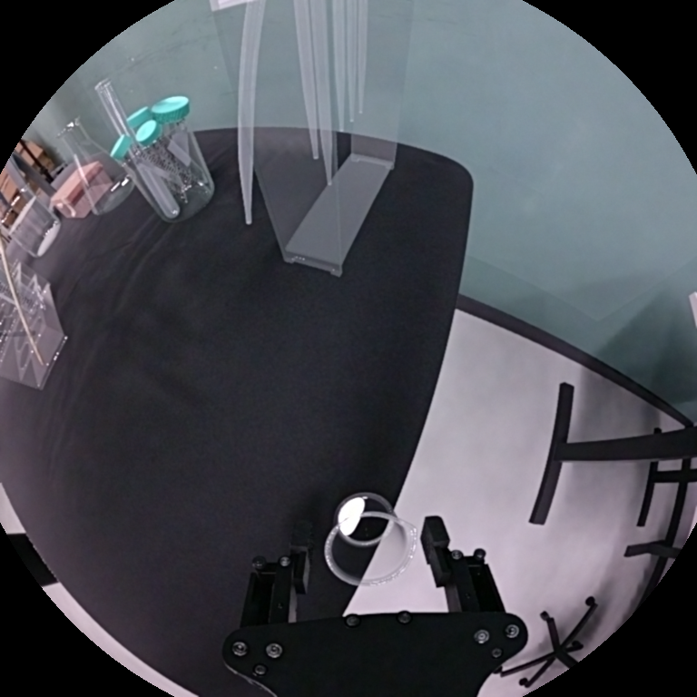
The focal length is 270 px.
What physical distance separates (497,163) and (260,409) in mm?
641

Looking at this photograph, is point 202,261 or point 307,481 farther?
point 202,261

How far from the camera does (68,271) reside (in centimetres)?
20.5

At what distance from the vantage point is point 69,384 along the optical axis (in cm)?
15.9

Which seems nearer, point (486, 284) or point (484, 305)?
point (486, 284)

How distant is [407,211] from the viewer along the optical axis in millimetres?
210

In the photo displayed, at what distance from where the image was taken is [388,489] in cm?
14.2

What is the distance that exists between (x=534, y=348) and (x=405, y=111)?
39.67 inches

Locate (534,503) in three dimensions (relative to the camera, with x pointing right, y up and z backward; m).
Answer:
(0.733, -0.611, -0.756)

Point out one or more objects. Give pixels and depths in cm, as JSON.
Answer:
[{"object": "clear conical glass flask", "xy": [103, 188], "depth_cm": 19.7}, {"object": "clear test tube rack", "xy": [51, 337], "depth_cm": 15.3}, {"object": "small clear beaker", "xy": [380, 543], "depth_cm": 12.7}]

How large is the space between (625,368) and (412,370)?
1.42m

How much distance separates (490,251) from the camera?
0.68 meters

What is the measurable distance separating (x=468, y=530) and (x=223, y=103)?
1.54m

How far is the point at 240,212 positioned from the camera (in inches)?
8.33

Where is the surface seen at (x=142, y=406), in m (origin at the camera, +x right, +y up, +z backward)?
(-0.155, -0.043, -0.156)

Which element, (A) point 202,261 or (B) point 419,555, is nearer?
(A) point 202,261

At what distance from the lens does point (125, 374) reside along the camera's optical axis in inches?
6.45

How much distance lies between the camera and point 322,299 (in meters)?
0.18
